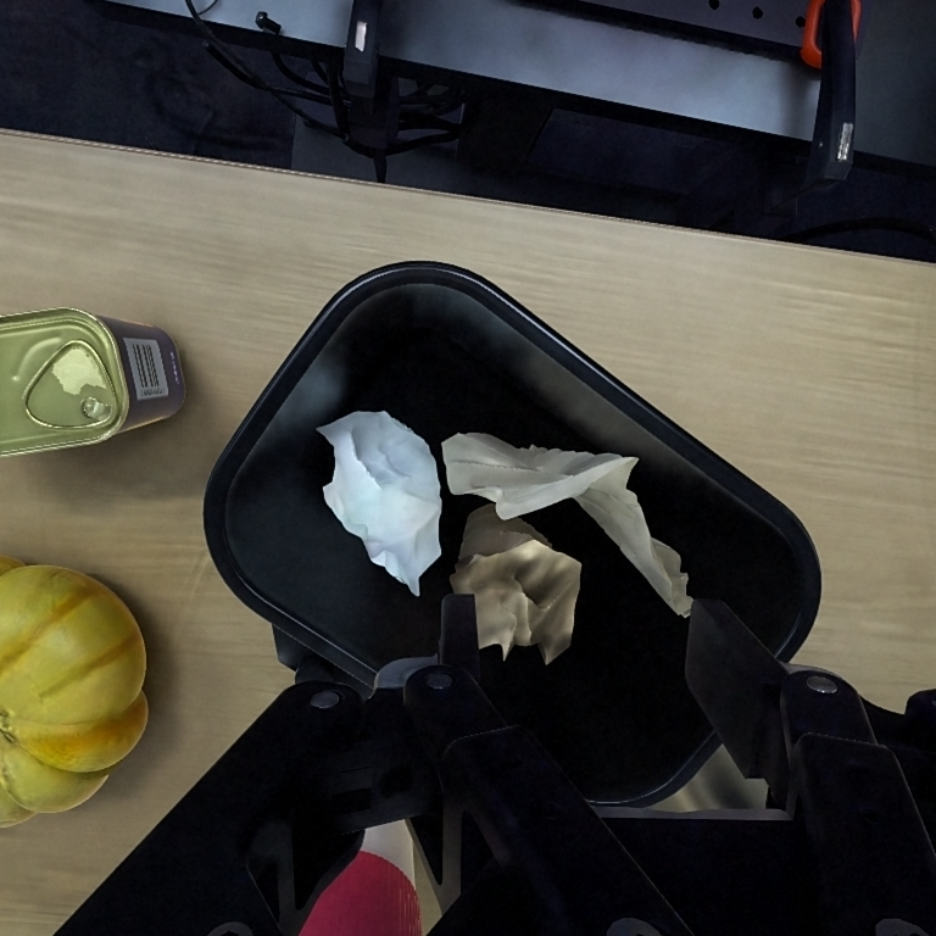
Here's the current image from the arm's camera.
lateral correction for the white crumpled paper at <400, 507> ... Left
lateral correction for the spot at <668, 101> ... Right
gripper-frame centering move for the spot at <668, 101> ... 4 inches right / 8 inches up
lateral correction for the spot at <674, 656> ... Right
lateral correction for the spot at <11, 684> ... Left
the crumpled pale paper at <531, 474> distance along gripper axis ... 3 inches
